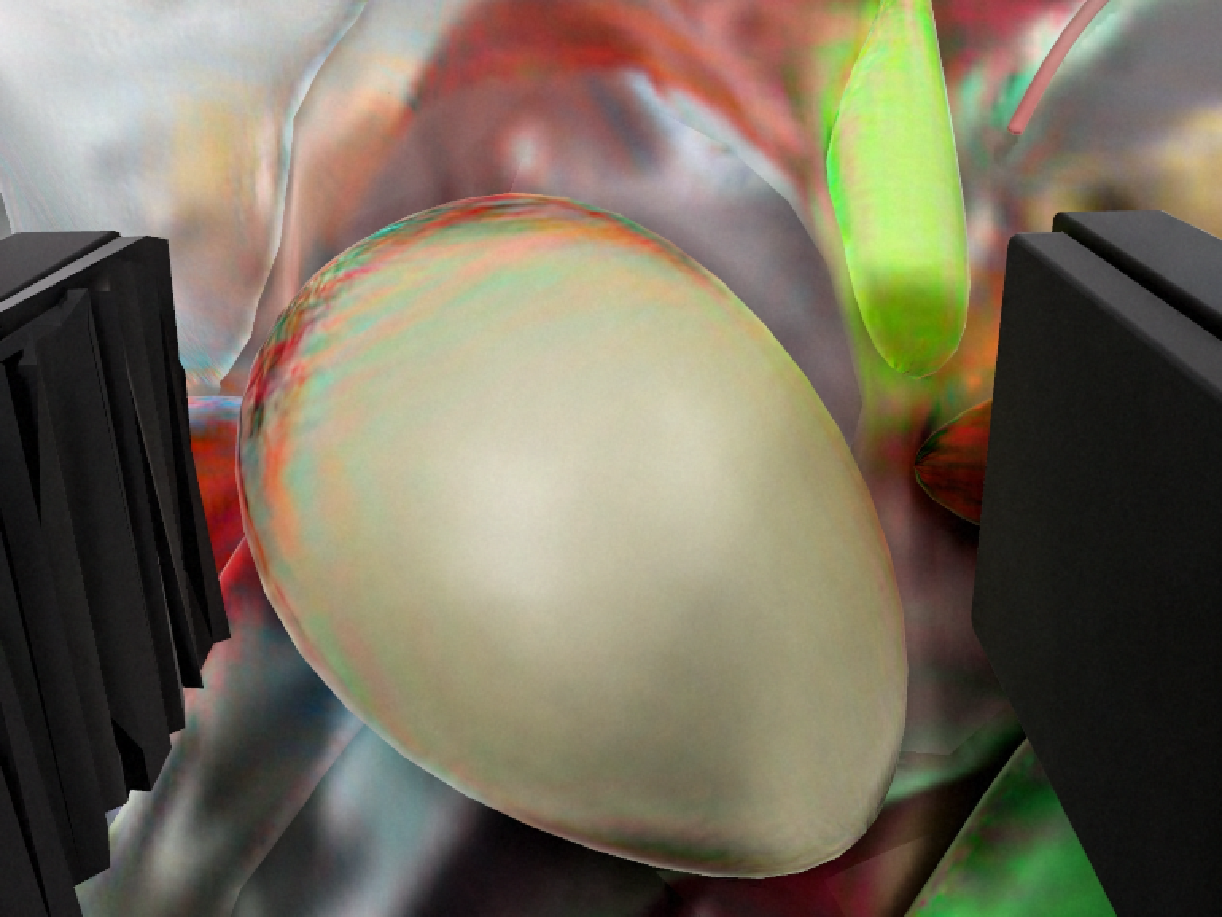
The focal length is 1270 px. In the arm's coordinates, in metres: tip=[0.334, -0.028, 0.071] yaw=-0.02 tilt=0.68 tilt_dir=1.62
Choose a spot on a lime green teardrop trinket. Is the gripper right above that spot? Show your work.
Lime green teardrop trinket: at (923, 253)
Going straight down, the gripper lands at: (610, 509)
Error right in the picture ~ 0.026 m
Error up in the picture ~ 0.020 m
Picture right, in the arm's axes = (cos(yaw), sin(yaw)) = (cos(-0.02), sin(-0.02)) = (1.000, -0.020)
Picture up, in the arm's axes = (-sin(yaw), cos(yaw)) = (0.020, 1.000)
Move = error right * picture right + error up * picture up = 0.026 * (1.000, -0.020) + 0.020 * (0.020, 1.000) = (0.026, 0.019) m
Target = tip + move = (0.334, -0.028) + (0.026, 0.019) = (0.360, -0.009) m
Length of the move = sqrt(0.026**2 + 0.019**2) = 0.032 m
Lined up (within 0.02 m)? 0.032 >= 0.02, so no
